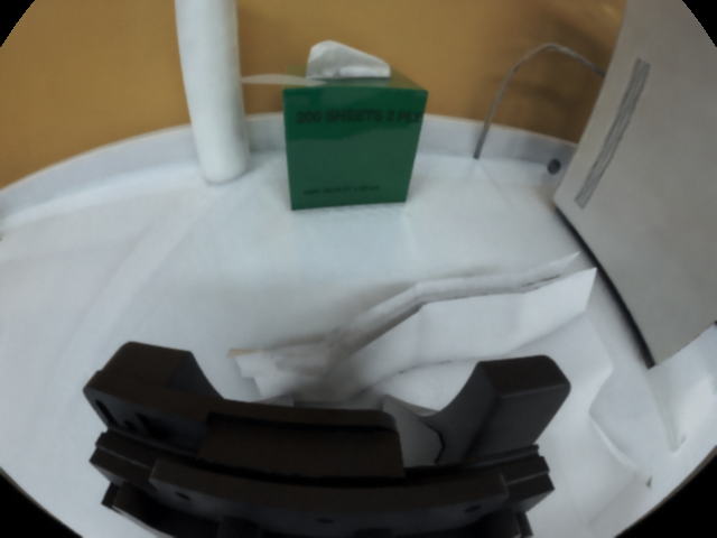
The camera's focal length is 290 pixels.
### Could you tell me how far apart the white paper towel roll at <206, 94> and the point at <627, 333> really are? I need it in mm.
About 474 millimeters.

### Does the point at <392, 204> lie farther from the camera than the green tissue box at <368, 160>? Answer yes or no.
Yes.

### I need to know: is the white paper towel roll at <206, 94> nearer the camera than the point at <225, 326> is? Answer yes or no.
No.

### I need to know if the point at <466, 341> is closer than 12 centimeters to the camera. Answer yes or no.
No.

